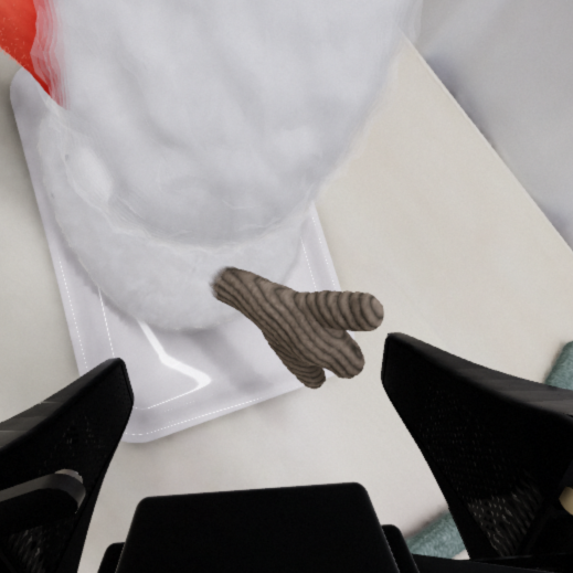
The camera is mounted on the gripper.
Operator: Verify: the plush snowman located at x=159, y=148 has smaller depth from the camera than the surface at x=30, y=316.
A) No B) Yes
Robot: B
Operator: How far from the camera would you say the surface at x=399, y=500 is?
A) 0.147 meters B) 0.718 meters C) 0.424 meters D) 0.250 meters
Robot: D
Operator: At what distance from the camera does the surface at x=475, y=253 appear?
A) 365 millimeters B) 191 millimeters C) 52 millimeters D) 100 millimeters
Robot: A
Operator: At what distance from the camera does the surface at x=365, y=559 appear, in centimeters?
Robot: 2.2 centimeters
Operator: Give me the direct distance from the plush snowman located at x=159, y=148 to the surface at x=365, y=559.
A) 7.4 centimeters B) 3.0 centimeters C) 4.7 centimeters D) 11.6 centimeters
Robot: A
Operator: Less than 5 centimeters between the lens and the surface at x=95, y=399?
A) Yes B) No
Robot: B
